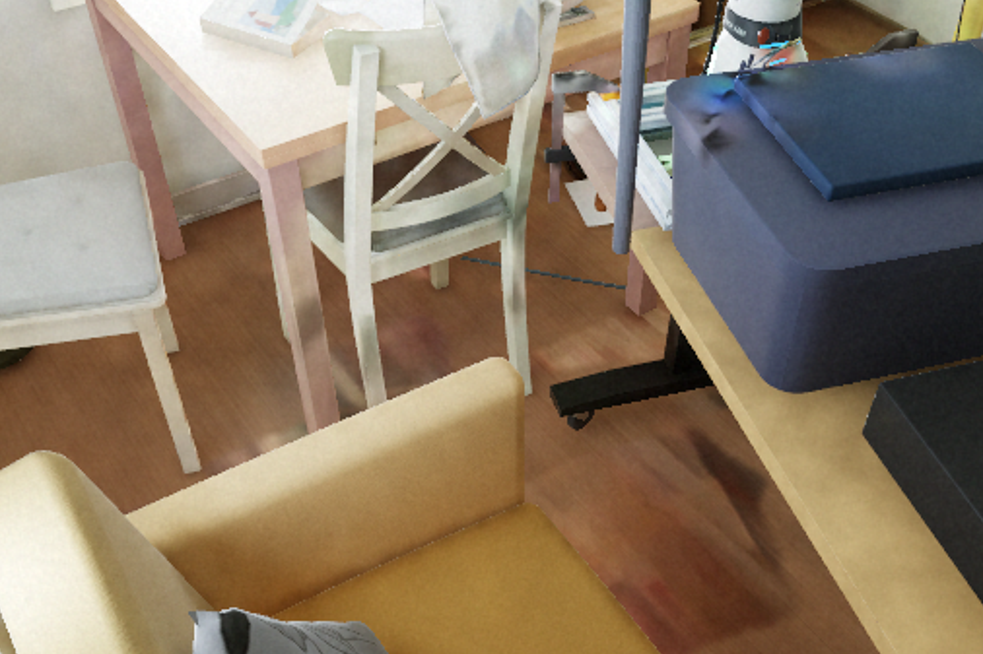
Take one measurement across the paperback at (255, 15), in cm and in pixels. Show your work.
Actual size: about 22.5 cm
Edges: (205, 9), (331, 24)
Size in pixels = sqrt((331 - 205)^2 + (24 - 9)^2) = 127 px
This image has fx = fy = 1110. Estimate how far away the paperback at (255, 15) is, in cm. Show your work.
Distance = focal length * actual size / size in pixels = 1110 * 22.5 / 127 = 196.7 cm
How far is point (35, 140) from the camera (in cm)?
249.0
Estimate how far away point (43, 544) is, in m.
1.066
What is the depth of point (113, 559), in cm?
108.1
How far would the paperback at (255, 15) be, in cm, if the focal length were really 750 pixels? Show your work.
Distance = focal length * actual size / size in pixels = 750 * 22.5 / 127 = 132.9 cm
